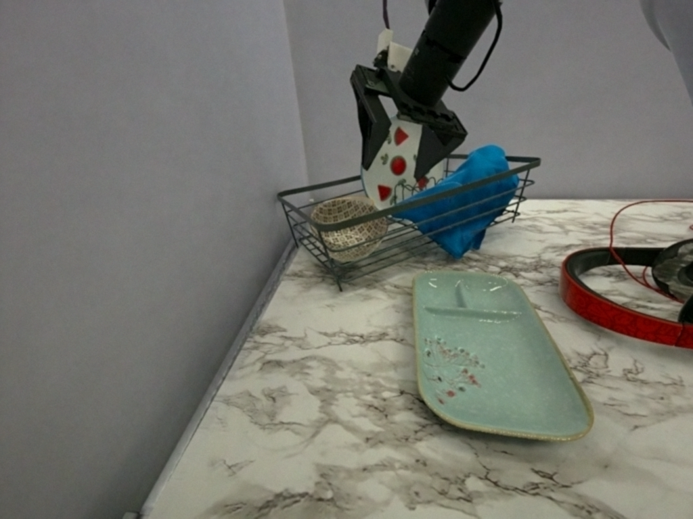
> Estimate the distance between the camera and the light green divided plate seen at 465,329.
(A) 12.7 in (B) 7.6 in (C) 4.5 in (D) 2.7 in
A
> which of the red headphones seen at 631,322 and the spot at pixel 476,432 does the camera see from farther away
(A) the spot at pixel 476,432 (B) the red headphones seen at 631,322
B
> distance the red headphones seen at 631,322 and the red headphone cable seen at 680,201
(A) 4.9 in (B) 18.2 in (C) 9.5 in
C
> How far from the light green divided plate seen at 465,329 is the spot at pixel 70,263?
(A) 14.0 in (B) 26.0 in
A
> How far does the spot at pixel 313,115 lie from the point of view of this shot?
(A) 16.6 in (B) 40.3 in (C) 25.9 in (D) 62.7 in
C
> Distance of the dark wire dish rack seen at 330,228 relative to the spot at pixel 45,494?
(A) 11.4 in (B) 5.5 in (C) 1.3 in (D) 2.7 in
A
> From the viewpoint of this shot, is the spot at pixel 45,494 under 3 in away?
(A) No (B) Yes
A
